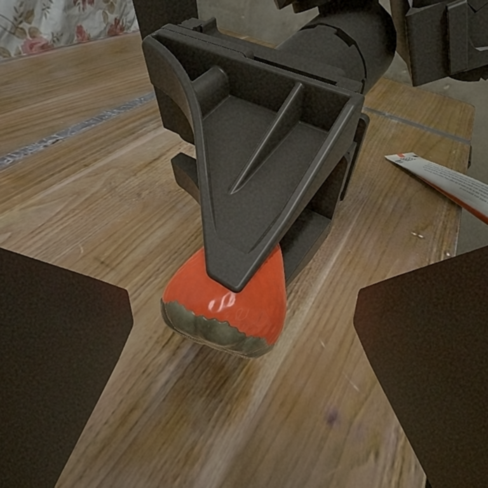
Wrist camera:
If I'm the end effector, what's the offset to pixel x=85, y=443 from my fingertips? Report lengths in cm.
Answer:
9.2 cm left, 13.7 cm down, 4.8 cm forward
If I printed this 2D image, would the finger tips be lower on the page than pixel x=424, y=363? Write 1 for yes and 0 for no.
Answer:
0
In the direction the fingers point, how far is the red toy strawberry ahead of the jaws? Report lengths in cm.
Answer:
0.8 cm
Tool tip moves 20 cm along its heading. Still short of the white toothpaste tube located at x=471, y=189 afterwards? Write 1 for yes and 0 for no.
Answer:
1
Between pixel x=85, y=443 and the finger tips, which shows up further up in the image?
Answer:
the finger tips
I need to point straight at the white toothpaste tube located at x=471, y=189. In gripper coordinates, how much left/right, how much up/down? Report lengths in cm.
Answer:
27.2 cm right, 7.3 cm down
